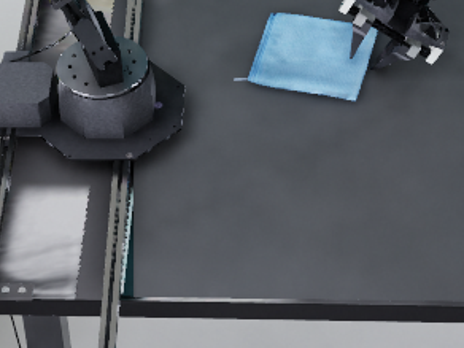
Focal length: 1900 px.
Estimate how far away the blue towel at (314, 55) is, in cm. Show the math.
Real size ≈ 15.7 cm
Endpoints: (259, 46), (366, 64)
Apparent size = sqrt((366 - 259)^2 + (64 - 46)^2) = 109 px
Depth = focal length * real size / apparent size = 1900 * 15.7 / 109 = 273.7 cm
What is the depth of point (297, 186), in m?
2.51
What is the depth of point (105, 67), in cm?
249.4
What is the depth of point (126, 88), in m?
2.52
